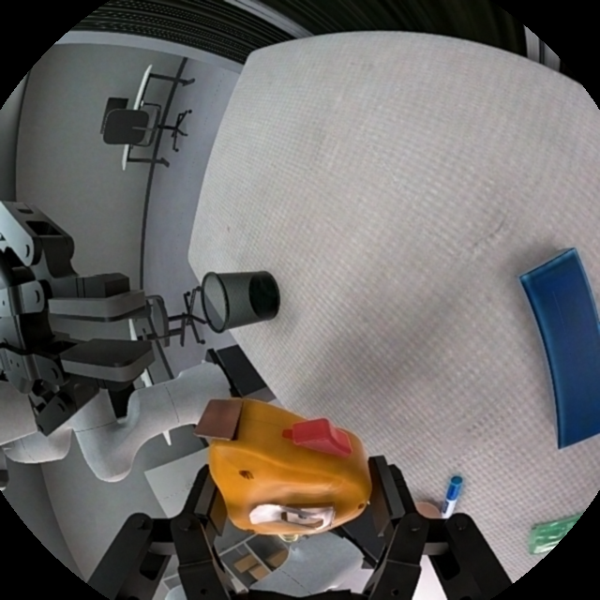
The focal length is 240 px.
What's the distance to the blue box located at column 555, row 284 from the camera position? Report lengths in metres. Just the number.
0.102
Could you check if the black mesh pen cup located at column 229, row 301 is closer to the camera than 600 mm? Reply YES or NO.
YES
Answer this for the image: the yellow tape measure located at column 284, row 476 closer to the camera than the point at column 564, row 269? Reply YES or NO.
YES
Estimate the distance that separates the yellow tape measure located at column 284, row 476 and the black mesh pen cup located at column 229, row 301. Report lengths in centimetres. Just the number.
25.6
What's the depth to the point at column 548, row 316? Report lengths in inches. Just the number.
4.2
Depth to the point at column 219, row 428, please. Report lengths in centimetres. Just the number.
7.2
